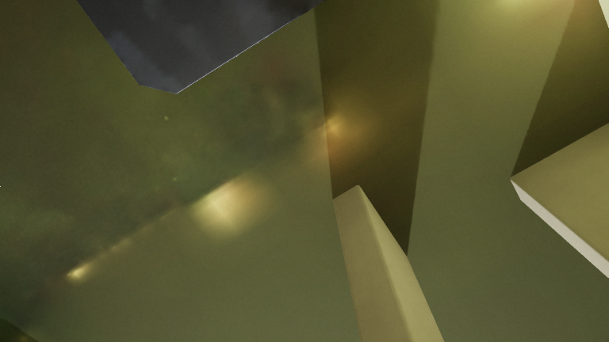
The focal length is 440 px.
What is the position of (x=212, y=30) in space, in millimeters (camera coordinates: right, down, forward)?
(-206, -313, 976)

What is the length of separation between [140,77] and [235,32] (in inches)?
9.65

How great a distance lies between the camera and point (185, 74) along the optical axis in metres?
1.01

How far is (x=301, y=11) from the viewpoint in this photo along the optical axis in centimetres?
96.6

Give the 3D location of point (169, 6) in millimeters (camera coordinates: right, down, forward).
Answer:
(-295, -358, 956)

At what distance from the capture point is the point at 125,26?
0.97 metres

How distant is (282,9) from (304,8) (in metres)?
0.05

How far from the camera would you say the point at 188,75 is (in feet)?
3.32

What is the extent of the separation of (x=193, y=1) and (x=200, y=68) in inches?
5.68

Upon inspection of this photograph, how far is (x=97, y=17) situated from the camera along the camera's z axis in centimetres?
96.0

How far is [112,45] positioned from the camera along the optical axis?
0.98 metres

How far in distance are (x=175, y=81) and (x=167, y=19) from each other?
0.14 meters

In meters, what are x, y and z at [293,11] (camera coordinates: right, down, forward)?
(-0.024, -0.352, 0.966)

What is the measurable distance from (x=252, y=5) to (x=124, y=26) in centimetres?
28.8

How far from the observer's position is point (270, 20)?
97.2cm

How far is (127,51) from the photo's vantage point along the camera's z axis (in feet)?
3.24

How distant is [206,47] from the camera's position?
98.9 centimetres
